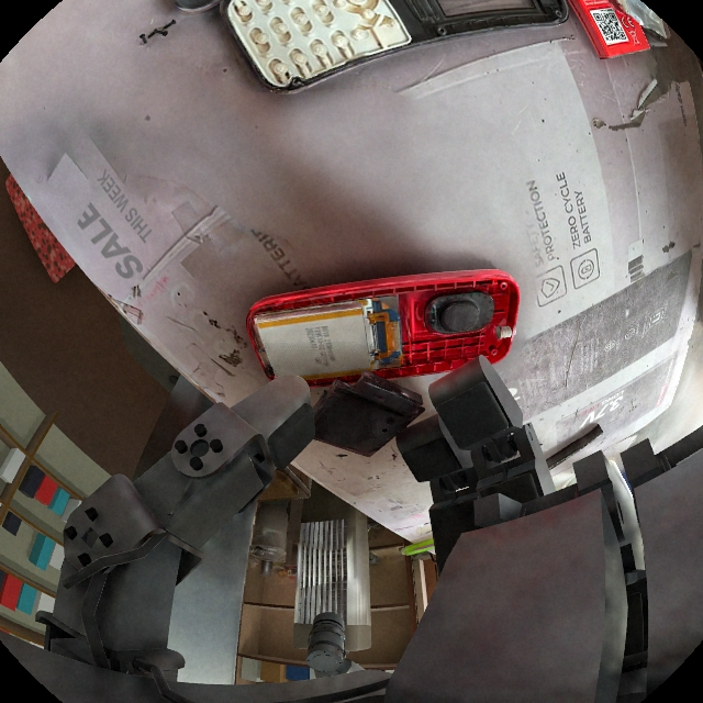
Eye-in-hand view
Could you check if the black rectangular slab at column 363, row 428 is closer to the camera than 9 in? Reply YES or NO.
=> YES.
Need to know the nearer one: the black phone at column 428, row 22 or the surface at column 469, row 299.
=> black phone at column 428, row 22
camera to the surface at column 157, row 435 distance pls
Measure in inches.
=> 15.1
